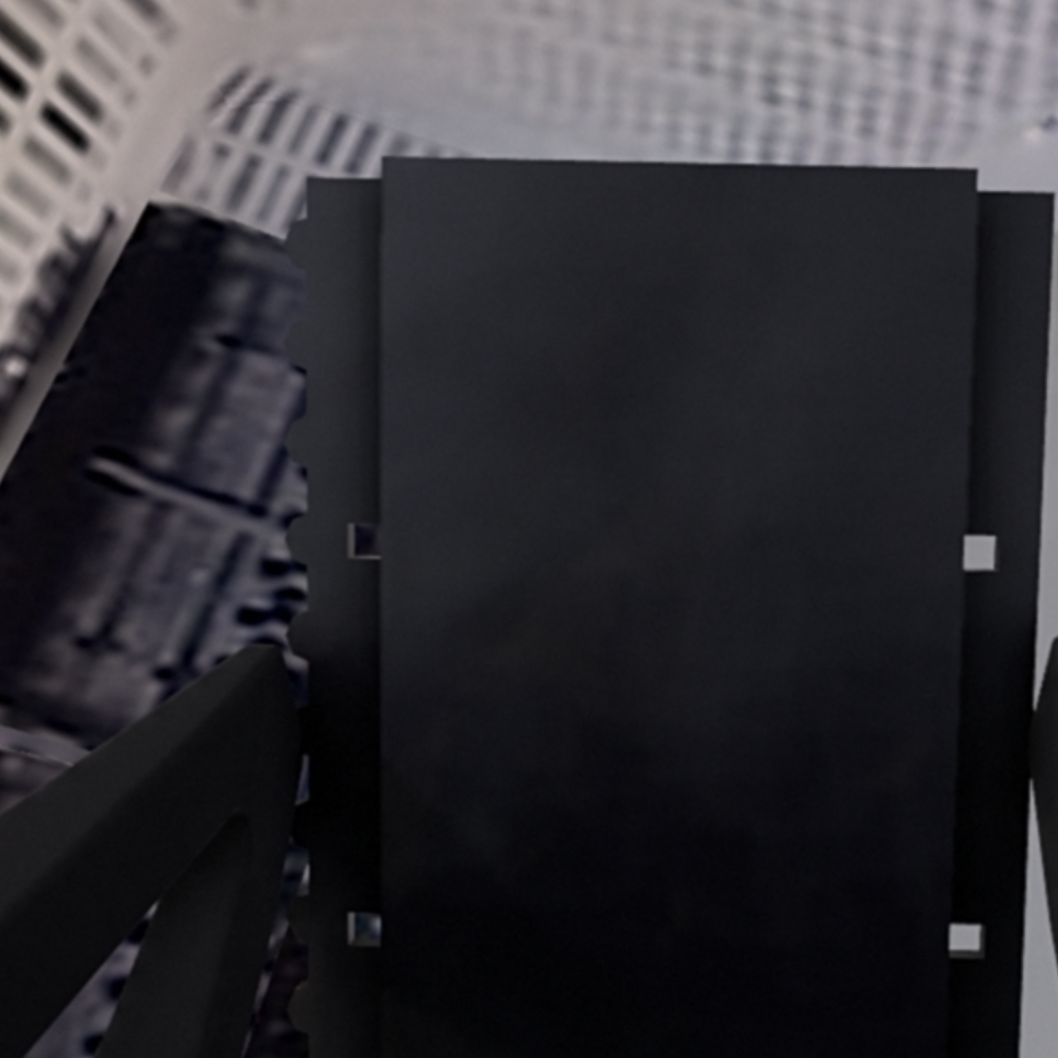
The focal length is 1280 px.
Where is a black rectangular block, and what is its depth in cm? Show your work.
Location: (731, 871)
Edge pixels: (309, 672), (1033, 687)
Size in pixels = √((1033 − 309)² + (687 − 672)²) = 724 px
Physical size ≈ 6.8 cm
Depth = focal length × physical size ÷ size in pixels = 1280 × 6.8 ÷ 724 = 12.0 cm
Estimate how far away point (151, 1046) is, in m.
0.098
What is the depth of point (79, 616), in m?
0.282
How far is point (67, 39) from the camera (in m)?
0.282
